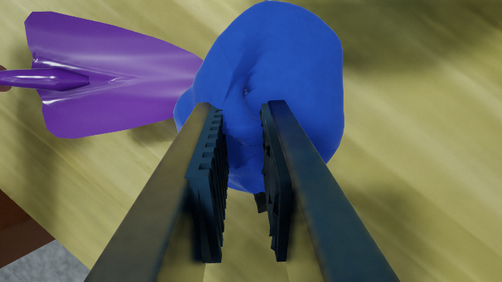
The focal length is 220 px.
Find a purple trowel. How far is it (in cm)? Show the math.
Pixel: (141, 88)
Edges: (79, 137), (113, 25)
Apparent size = sqrt((113 - 79)**2 + (137 - 25)**2) = 117 px
True size ~ 6.7 cm
Distance from the camera = focal length * true size / apparent size = 220 * 6.7 / 117 = 12.6 cm
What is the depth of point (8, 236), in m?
0.33
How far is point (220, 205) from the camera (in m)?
0.05
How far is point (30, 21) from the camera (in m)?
0.11
